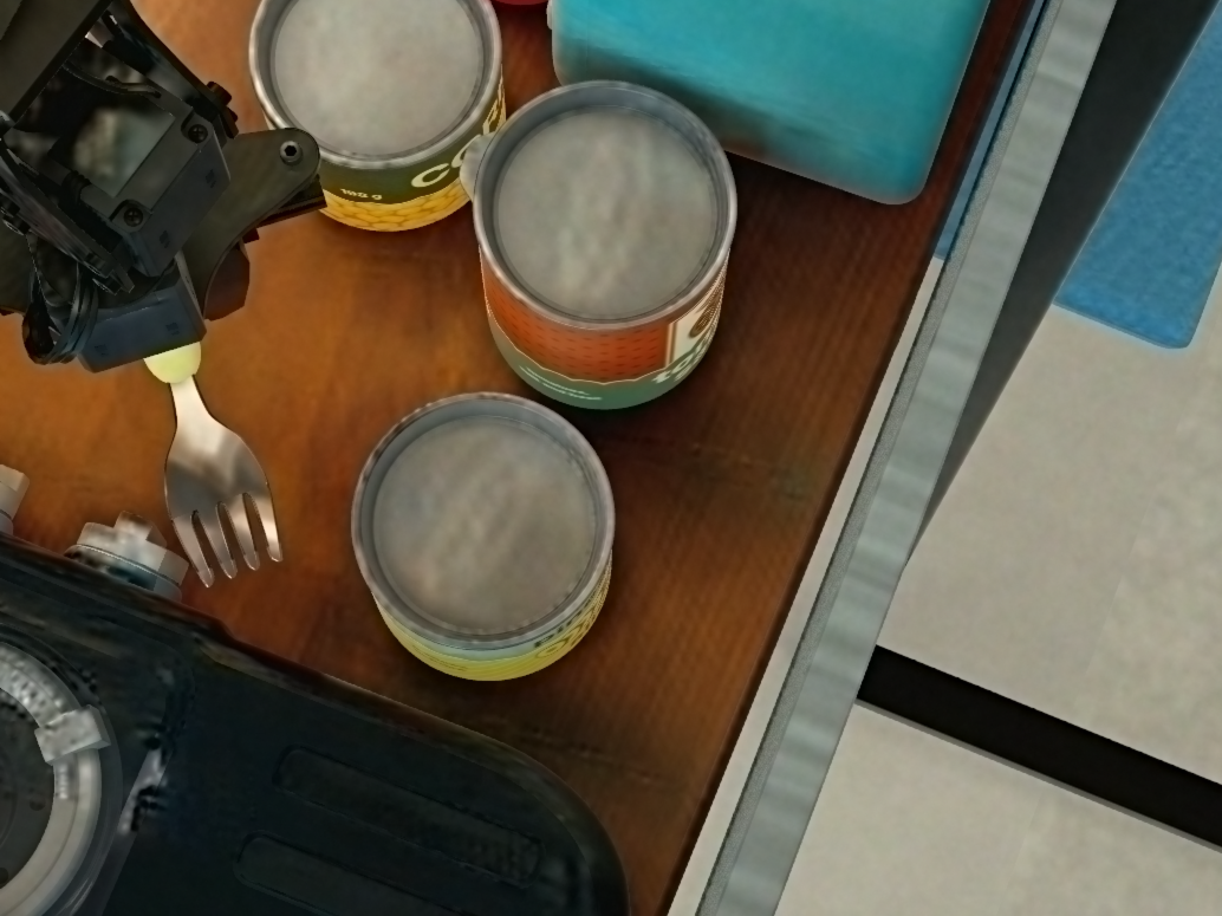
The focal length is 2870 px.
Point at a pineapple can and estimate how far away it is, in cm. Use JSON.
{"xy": [494, 486], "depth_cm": 73.2}
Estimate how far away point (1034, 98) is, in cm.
48.7
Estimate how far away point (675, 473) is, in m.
0.79
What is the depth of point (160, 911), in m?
0.71
